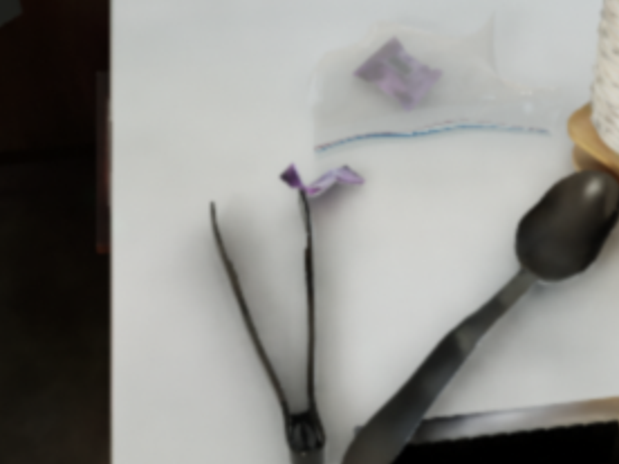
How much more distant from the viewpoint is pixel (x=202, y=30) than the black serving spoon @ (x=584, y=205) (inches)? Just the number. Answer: 6.7
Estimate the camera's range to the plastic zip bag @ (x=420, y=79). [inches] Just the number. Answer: 43.7
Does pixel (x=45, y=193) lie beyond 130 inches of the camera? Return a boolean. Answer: false
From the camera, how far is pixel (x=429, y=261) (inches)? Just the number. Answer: 40.4
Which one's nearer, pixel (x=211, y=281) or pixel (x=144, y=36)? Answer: pixel (x=211, y=281)
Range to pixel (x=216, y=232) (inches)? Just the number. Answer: 39.9
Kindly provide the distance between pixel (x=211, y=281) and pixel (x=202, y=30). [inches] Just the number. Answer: 10.7
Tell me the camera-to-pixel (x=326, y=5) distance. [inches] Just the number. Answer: 48.0
